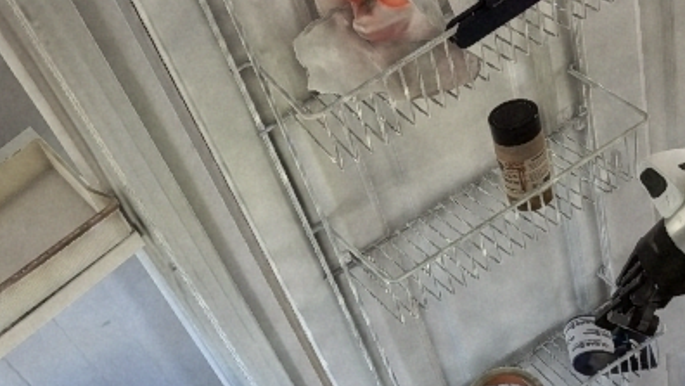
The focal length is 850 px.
How far apart are pixel (x=38, y=272) and pixel (x=123, y=90) in real space, point to point?
18.0 centimeters
What distance is pixel (x=184, y=142) from the camera at?
77.7 centimeters
Need depth of pixel (x=606, y=12) from the camera.
88.5 centimeters
